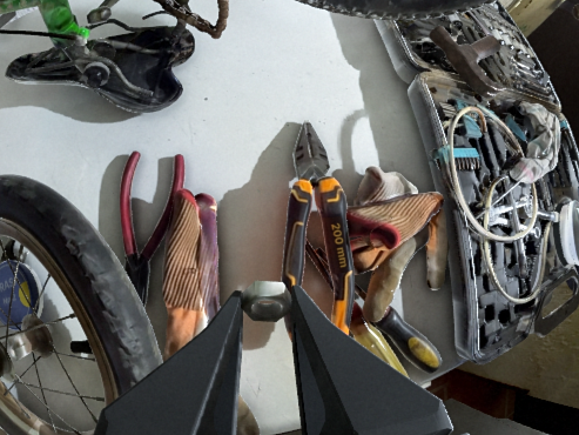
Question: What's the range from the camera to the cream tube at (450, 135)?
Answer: Approx. 9.6 inches

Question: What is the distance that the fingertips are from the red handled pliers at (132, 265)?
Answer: Approx. 6.5 inches

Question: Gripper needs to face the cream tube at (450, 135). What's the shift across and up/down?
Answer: Right by 7.3 inches, up by 1.6 inches

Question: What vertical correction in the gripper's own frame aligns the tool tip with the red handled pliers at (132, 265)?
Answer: Down by 2.3 inches

